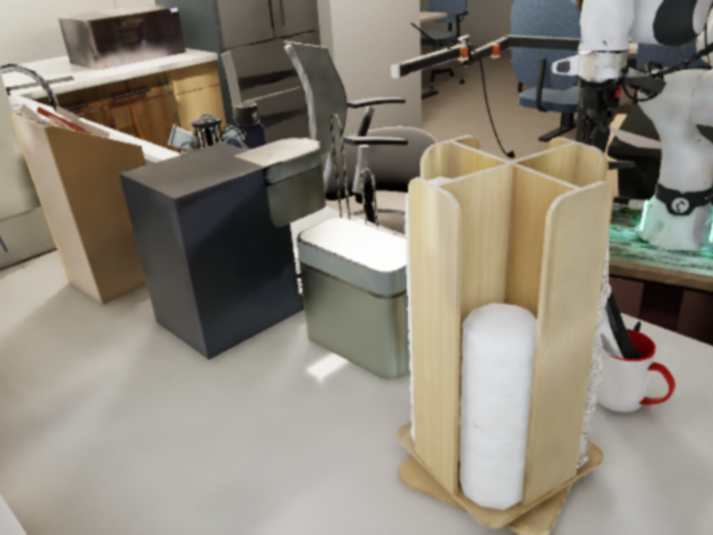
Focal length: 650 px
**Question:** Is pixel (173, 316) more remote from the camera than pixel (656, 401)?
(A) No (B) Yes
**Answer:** B

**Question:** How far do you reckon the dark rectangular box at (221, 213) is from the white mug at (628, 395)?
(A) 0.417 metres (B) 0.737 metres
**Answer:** B

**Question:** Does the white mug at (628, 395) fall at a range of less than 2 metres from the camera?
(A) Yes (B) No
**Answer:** A

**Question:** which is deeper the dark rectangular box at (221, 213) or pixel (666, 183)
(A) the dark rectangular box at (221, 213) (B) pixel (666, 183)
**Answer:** B

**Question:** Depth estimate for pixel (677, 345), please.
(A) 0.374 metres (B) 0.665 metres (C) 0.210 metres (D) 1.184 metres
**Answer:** D

